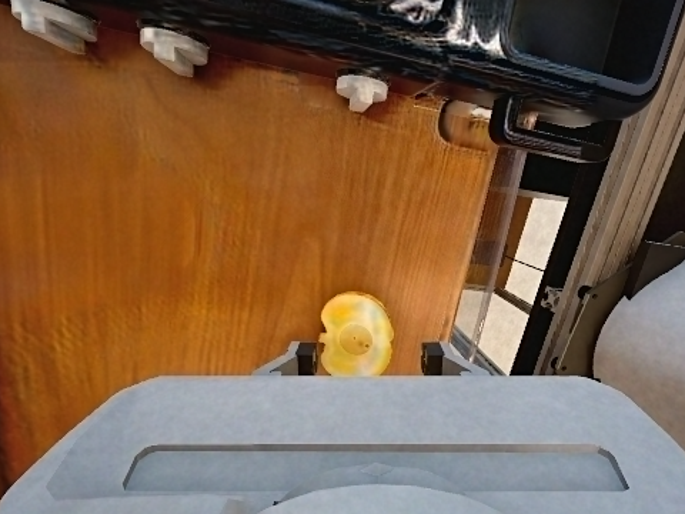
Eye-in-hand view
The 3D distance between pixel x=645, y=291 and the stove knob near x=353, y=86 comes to 27cm.
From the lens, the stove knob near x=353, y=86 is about 17cm away.
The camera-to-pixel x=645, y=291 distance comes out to 24cm.
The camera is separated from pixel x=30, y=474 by 9cm.
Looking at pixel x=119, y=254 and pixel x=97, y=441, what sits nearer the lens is pixel x=97, y=441.
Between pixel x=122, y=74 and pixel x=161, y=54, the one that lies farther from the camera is pixel x=122, y=74.
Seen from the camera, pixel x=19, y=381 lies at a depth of 21cm.
